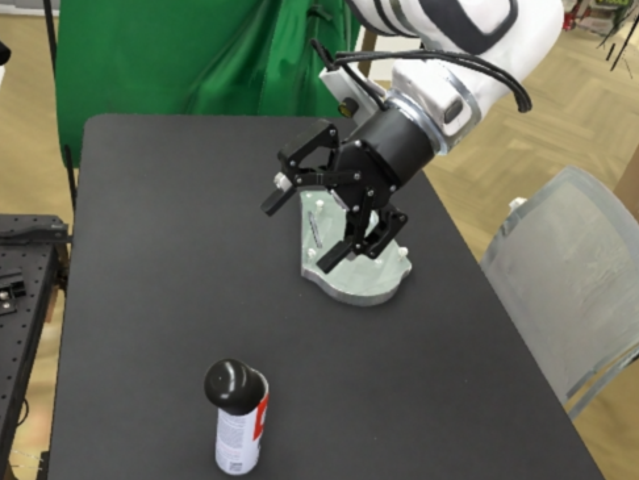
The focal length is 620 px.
As far as I can tell, the white spray can at (243, 437) is 675 mm from the camera.
As far as I can tell, the spot at (13, 372) is 784 mm from the camera.
As far as I can tell, the spot at (87, 455) is 718 mm from the camera.
As far as I can tell, the spot at (38, 243) is 978 mm from the camera.
